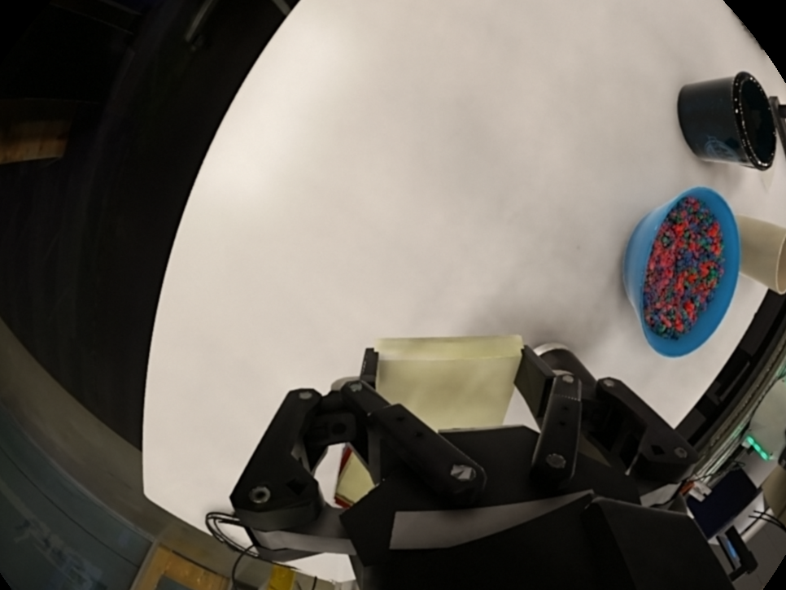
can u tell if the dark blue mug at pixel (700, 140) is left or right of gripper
Right
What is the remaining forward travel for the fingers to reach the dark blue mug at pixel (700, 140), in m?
0.080 m
